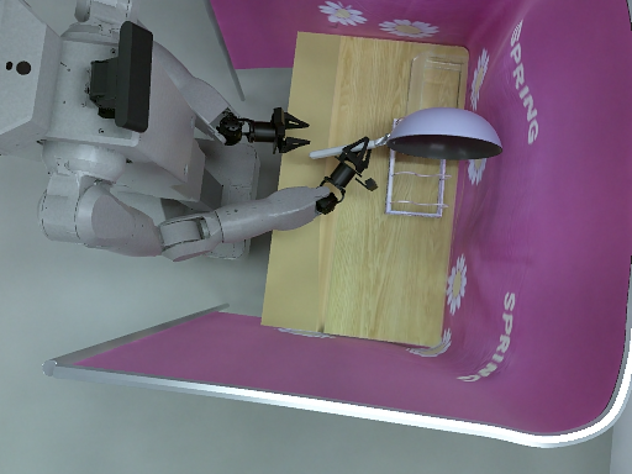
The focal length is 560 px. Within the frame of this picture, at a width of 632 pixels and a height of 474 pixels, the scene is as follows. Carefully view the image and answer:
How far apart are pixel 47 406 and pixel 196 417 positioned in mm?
685

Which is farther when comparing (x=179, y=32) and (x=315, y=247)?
(x=179, y=32)

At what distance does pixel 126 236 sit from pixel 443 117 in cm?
82.1

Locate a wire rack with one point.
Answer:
(440,190)

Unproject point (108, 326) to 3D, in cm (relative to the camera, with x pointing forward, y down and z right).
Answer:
(259.2, 41.4, -96.3)

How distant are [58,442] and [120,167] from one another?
1967 mm

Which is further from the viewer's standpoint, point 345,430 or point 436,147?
point 345,430

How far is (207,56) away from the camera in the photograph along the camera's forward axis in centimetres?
268.9

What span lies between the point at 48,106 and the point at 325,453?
2064 millimetres

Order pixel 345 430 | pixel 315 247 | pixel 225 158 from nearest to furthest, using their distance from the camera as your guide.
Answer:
pixel 315 247 → pixel 225 158 → pixel 345 430

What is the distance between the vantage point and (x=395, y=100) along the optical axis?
6.332 ft

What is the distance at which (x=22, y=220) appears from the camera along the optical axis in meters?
2.622

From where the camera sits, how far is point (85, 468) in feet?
8.352

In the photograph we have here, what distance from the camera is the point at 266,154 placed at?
265.9 cm

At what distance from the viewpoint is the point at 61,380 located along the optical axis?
8.438 ft

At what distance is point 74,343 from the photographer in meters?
2.585

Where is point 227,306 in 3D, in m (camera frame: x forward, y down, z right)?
(2.550, 0.318, -0.402)

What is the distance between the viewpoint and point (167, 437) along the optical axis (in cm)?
256.0
